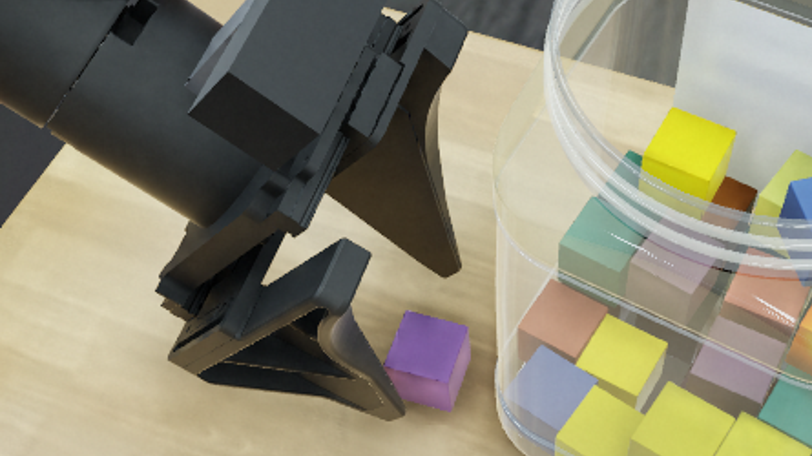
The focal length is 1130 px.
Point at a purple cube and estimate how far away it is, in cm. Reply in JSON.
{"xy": [440, 358], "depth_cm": 41.8}
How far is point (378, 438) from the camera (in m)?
0.429
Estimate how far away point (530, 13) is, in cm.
157.2
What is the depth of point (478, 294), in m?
0.463
